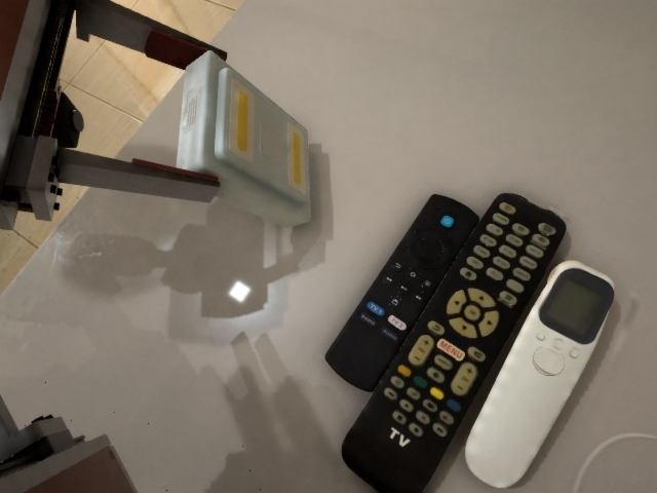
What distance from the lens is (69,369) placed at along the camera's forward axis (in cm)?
28.6

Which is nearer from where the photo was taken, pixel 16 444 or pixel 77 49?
pixel 16 444

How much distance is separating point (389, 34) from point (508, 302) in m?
0.256

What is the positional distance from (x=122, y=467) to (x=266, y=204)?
0.518 ft

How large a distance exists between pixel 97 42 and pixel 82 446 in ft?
6.129

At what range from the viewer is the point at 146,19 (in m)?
0.209

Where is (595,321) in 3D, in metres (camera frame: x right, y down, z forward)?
(0.150, 0.042, 0.208)

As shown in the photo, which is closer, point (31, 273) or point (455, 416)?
point (455, 416)

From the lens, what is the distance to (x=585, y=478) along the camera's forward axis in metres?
0.215

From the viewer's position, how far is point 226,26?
14.57 inches

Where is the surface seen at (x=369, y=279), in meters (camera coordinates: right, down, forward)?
(0.030, 0.024, 0.270)

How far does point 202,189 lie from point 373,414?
0.165 m

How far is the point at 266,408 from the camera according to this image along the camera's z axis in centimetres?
25.5

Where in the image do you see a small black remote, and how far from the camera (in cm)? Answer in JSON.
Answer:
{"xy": [372, 328], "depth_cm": 24.2}

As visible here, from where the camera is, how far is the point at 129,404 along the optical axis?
270 millimetres

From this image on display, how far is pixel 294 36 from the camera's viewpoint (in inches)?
13.86

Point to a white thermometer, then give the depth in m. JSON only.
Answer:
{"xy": [524, 399], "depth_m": 0.208}

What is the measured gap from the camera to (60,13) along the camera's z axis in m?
0.182

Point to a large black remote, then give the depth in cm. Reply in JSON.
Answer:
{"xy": [460, 355], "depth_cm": 22.5}

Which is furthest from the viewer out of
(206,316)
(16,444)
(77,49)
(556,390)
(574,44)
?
(77,49)
